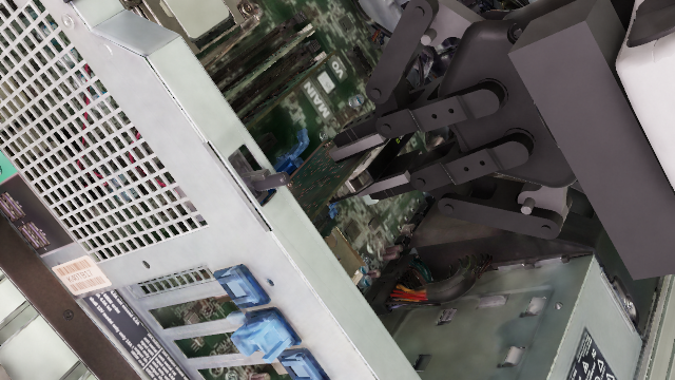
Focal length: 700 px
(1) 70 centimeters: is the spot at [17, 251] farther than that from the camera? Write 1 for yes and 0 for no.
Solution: 0
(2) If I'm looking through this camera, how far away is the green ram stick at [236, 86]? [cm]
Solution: Its depth is about 40.4 centimeters.
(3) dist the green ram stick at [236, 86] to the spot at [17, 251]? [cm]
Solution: Estimated: 15.0 centimeters.
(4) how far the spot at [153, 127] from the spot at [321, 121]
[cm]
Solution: My estimate is 25.5 centimeters.
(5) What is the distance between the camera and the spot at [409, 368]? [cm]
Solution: Maybe 26.0 centimeters.
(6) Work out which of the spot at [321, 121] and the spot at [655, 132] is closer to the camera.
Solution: I'd say the spot at [655, 132].
